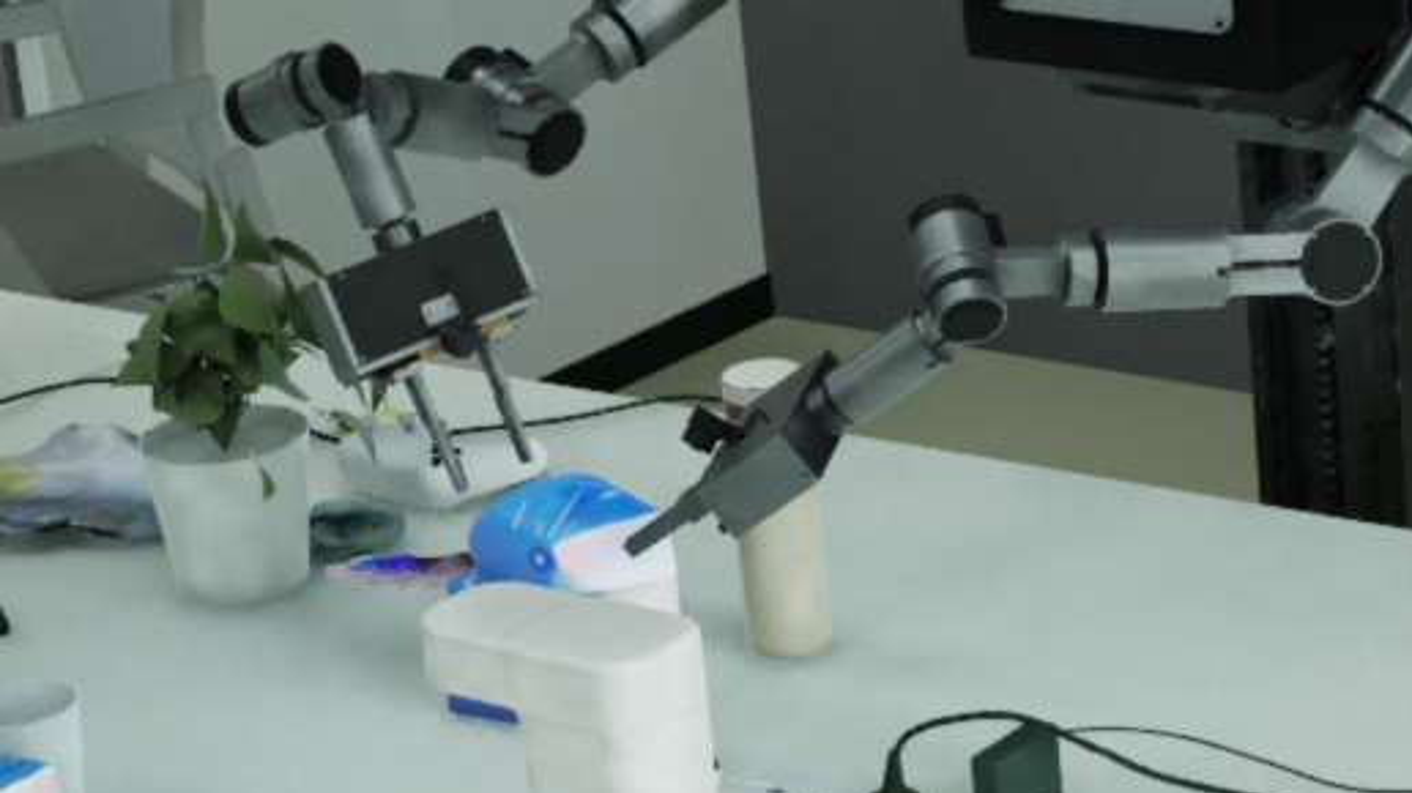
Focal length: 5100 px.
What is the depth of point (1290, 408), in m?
4.250
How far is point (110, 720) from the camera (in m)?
3.840
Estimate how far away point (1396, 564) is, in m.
3.901
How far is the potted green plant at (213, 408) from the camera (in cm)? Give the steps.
Actual size ≈ 27.2 cm
Endpoints: (201, 601), (223, 260)
Apparent size = √((223 − 201)² + (601 − 260)²) = 342 px
Depth = focal length × actual size ÷ apparent size = 5100 × 27.2 ÷ 342 = 405.6 cm
